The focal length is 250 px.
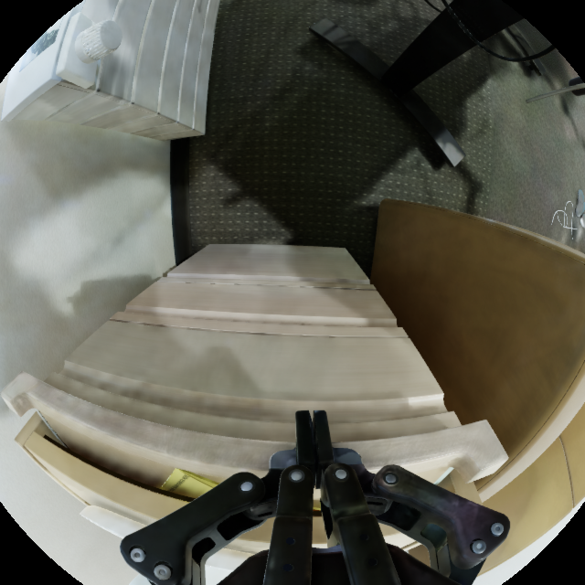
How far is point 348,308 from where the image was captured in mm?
333

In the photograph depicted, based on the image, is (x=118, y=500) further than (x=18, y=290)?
No

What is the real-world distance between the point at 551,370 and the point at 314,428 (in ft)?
0.68

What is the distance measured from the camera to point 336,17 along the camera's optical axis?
1.415 feet

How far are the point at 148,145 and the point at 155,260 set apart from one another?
285mm

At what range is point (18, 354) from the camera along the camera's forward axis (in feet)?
0.56

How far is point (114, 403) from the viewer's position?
0.15 m

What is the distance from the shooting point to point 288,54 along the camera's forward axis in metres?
0.51

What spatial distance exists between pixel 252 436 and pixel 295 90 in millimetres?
811

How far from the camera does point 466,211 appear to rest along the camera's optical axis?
0.69 m

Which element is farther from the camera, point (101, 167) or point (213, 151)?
point (213, 151)

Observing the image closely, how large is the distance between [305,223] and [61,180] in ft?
2.09

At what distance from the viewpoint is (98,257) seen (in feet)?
1.13

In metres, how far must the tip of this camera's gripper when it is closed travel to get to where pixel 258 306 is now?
0.22

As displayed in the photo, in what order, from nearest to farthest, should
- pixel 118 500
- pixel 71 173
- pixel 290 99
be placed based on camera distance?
pixel 118 500 → pixel 71 173 → pixel 290 99

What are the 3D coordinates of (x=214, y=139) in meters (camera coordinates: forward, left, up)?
(0.624, 0.236, 0.463)

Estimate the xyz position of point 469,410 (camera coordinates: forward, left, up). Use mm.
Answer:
(224, -216, -145)

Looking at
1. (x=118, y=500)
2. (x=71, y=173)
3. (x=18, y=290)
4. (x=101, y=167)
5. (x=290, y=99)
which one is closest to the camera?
(x=118, y=500)

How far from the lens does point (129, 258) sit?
444 millimetres

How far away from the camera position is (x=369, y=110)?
581 millimetres

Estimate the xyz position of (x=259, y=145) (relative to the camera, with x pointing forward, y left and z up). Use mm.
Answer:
(637, 98, 432)

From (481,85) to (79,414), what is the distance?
4.073 ft

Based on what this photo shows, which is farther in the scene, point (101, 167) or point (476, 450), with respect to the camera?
point (101, 167)

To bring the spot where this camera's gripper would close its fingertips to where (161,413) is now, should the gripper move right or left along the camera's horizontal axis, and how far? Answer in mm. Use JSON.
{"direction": "left", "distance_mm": 110}

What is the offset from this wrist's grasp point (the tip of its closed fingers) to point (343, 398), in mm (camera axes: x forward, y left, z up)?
(63, -30, -14)

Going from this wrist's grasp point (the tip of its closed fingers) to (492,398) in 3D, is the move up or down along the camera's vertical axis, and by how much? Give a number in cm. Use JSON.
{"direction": "down", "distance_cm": 4.5}

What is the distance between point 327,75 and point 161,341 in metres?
0.80
